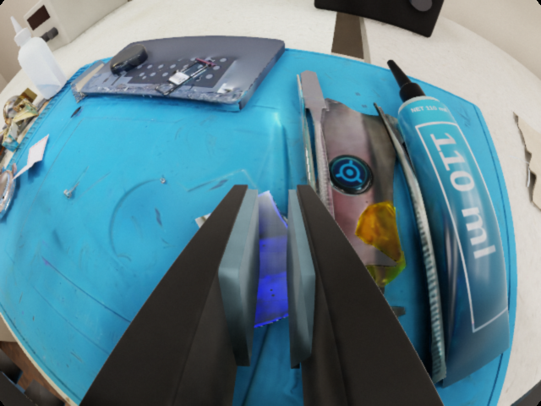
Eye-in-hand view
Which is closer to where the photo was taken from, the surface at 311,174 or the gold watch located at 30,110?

the surface at 311,174

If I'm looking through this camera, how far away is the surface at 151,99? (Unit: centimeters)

roughly 11.9 centimeters

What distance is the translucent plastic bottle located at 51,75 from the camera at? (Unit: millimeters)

roughly 130 millimeters

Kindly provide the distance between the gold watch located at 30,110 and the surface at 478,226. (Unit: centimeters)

roughly 34.7 centimeters

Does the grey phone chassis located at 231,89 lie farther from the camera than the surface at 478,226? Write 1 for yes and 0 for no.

1

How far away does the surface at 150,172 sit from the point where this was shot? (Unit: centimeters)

roughly 9.9 centimeters

